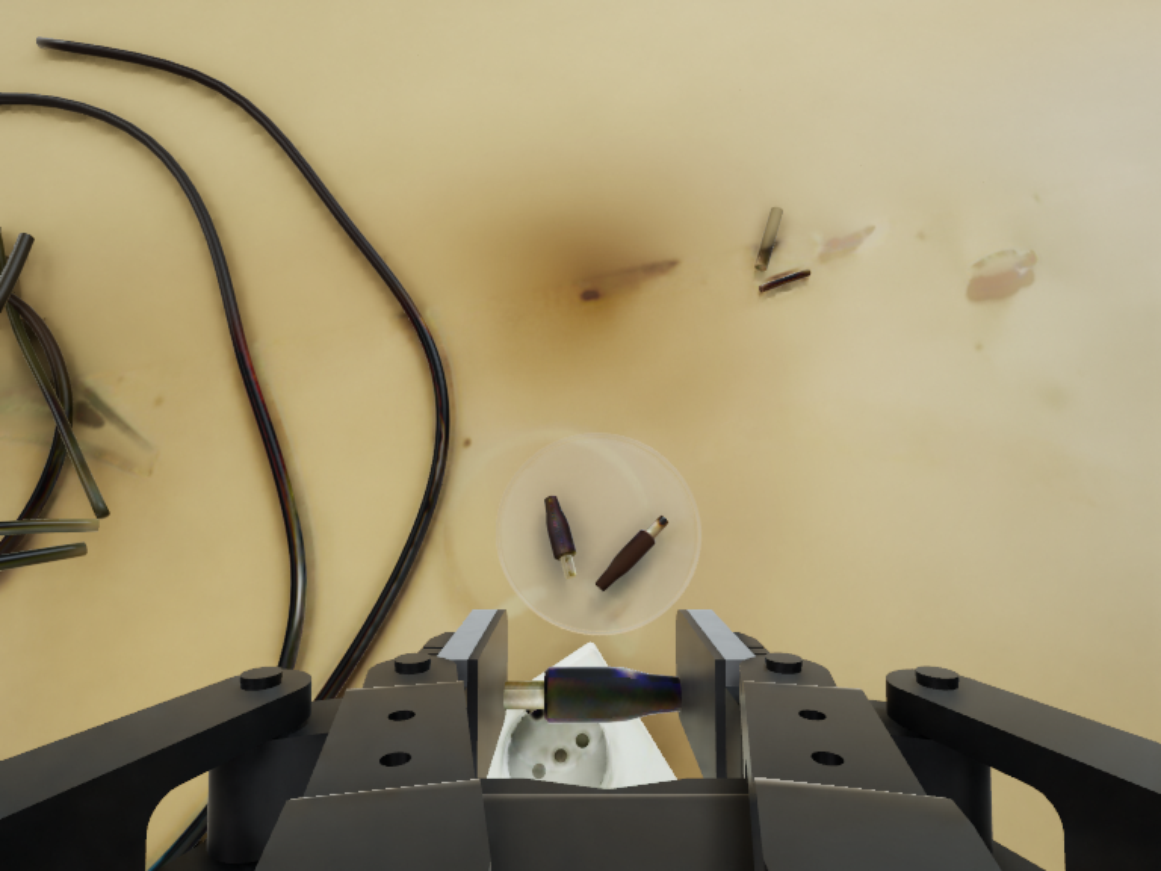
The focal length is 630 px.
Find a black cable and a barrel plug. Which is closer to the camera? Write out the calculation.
Black cable: pixel (295, 158), depth ≈ 37.0 cm
Barrel plug: pixel (570, 691), depth ≈ 12.4 cm
Comparison: 12.4 < 37.0
Closer: barrel plug
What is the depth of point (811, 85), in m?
0.409
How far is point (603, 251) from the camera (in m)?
0.357
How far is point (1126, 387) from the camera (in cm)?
32.8
